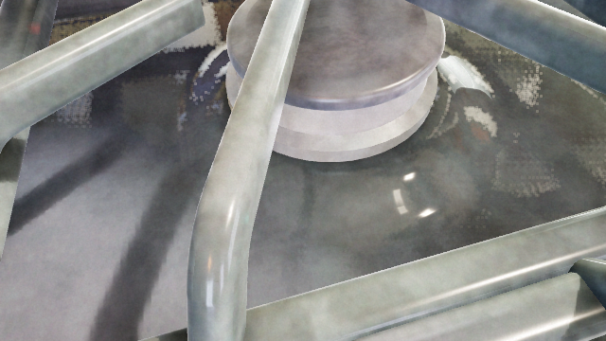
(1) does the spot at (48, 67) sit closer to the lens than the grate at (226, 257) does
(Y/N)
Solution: N
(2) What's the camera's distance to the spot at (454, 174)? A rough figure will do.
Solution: 0.14 meters
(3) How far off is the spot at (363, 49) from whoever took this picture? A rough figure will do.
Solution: 0.13 meters
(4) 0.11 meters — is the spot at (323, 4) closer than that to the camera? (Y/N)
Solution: N
